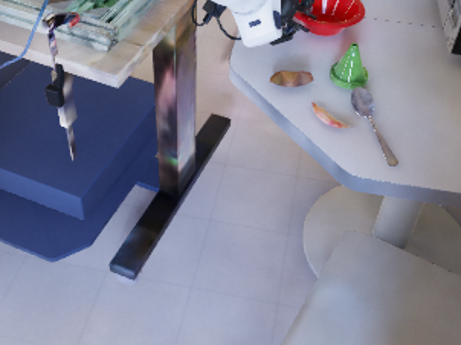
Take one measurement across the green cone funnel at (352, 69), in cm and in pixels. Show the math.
Actual size ≈ 6.3 cm
Edges: (341, 59), (367, 83)
Apparent size = √((367 - 341)² + (83 - 59)²) = 35 px
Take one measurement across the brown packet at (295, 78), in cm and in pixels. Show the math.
Actual size ≈ 7.3 cm
Edges: (270, 78), (312, 78)
Apparent size = 312 - 270 = 42 px
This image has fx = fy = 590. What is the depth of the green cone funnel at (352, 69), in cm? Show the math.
Distance = focal length × actual size / apparent size = 590 × 6.3 / 35 = 106.2 cm
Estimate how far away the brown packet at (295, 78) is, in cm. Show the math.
Distance = focal length × actual size / apparent size = 590 × 7.3 / 42 = 102.5 cm
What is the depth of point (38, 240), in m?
1.469
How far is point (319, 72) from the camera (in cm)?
106.3
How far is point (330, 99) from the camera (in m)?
1.008
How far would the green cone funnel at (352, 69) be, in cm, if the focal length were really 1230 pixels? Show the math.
Distance = focal length × actual size / apparent size = 1230 × 6.3 / 35 = 221.4 cm
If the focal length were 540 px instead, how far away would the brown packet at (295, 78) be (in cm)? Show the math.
Distance = focal length × actual size / apparent size = 540 × 7.3 / 42 = 93.9 cm
